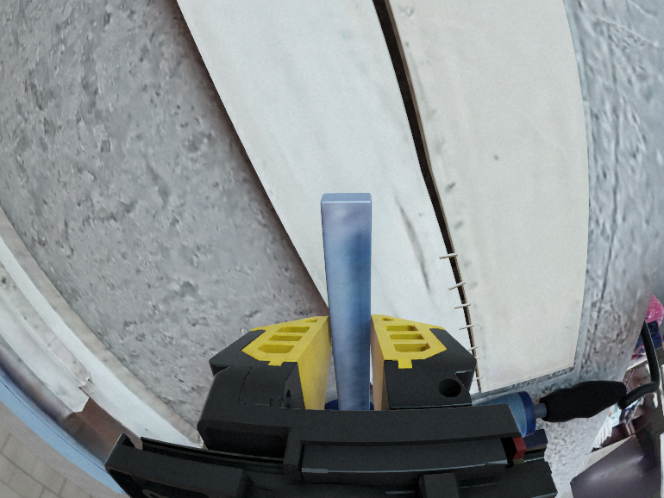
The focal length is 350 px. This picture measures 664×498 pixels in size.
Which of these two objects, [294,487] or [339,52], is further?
[339,52]

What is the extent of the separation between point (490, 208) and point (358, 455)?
13.9 cm

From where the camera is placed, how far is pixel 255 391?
0.072 metres

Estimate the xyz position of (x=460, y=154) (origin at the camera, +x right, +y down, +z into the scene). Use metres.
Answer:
(0.058, -0.044, 0.147)

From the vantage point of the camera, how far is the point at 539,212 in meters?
0.156

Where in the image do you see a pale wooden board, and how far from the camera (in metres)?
[462, 2], 0.111 metres

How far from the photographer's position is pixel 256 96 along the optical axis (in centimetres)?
14.0

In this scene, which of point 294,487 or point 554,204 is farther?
point 554,204

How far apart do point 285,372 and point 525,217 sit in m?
0.144

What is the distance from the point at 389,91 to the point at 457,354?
108mm

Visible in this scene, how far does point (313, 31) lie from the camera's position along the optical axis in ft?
0.407

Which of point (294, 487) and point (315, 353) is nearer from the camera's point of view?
point (294, 487)

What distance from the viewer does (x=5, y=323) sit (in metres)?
0.200

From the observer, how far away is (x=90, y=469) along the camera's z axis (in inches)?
10.69

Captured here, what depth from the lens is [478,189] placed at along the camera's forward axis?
15.4 cm

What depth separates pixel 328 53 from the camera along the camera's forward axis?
0.423 ft

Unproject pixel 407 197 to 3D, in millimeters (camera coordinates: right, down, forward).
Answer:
(35, -25, 160)

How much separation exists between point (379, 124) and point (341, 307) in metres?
0.080
